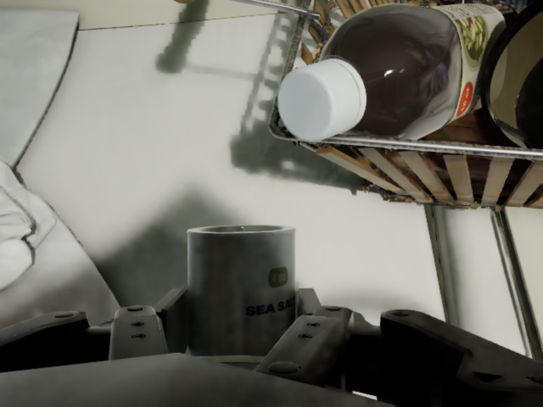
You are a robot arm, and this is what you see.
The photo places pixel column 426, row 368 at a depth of 5.3 inches.
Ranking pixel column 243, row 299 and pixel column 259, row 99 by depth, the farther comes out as pixel column 259, row 99.
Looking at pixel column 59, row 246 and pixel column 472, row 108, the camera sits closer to pixel column 472, row 108.
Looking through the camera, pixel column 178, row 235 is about 12.2 inches away.
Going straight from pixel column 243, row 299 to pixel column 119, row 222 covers 7.3 inches.
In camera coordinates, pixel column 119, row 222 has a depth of 12.6 inches.
